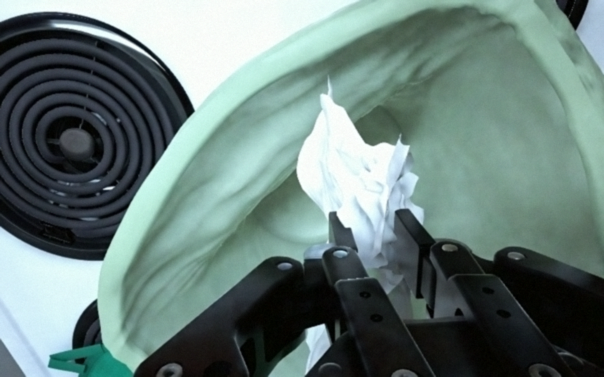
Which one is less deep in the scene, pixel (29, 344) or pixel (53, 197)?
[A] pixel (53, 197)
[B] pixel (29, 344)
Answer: [A]
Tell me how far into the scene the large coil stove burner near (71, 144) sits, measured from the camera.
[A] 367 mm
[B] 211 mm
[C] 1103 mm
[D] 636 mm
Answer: [A]
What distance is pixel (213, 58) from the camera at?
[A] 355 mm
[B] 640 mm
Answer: [A]
